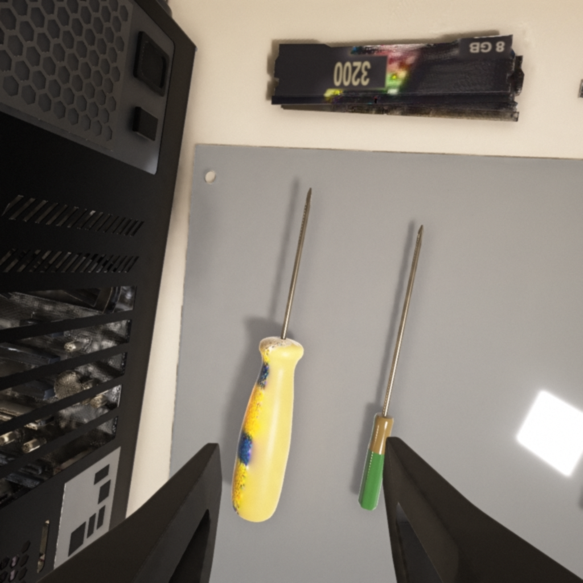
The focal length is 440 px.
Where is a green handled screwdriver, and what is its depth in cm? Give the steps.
Pixel: (375, 455)
Edges: (366, 509), (421, 225)
Apparent span = √((421 - 366)² + (509 - 225)²) = 289 px
Physical span ≈ 16.8 cm
Depth = focal length × physical span / apparent span = 440 × 16.8 / 289 = 25.6 cm
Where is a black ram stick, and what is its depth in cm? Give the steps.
Pixel: (364, 66)
Edges: (273, 77), (514, 68)
Apparent span = √((514 - 273)² + (77 - 68)²) = 241 px
Physical span ≈ 13.1 cm
Depth = focal length × physical span / apparent span = 440 × 13.1 / 241 = 23.9 cm
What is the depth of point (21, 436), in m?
0.287
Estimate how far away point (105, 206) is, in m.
0.220
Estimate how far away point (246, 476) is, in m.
0.252
